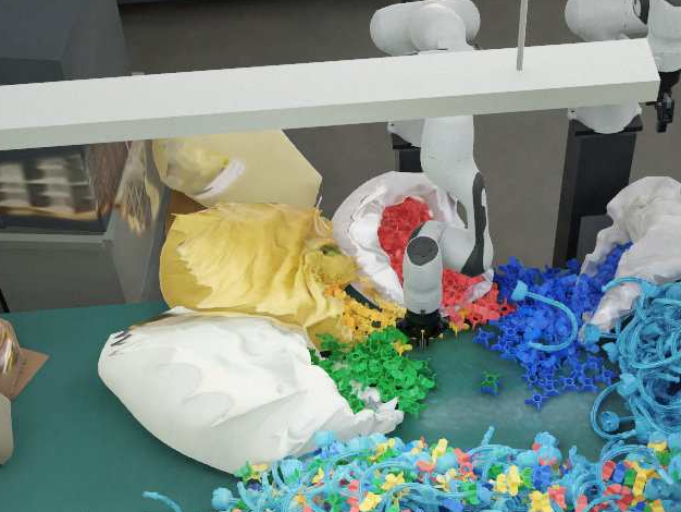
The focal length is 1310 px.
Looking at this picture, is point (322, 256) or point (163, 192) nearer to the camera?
point (322, 256)

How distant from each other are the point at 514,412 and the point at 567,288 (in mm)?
363

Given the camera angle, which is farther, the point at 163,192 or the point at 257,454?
the point at 163,192

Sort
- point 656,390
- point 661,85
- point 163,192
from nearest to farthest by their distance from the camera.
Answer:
point 661,85, point 656,390, point 163,192

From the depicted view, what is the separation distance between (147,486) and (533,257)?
1.76m

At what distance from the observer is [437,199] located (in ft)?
10.15

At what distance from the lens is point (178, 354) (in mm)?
2764

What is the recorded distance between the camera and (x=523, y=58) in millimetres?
1649

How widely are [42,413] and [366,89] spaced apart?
1684 mm

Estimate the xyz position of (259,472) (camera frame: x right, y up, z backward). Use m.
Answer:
(-0.169, -0.451, -2.736)

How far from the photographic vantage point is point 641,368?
2835mm

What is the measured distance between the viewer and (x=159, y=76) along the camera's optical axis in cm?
165.6

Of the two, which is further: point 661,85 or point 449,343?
point 449,343

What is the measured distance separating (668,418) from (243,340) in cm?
97.2

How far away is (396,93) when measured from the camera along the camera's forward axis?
1617 millimetres

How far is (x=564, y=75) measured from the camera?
1.62 m

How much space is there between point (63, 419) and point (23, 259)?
568 mm

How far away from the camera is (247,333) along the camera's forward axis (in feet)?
9.37

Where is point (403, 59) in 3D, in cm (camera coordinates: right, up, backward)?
(7.9, 24.9, -165.7)

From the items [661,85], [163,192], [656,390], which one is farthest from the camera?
[163,192]

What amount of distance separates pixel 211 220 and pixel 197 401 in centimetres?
40.5

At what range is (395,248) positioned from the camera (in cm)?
319.7

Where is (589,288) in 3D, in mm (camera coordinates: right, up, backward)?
(595, -77, -3122)
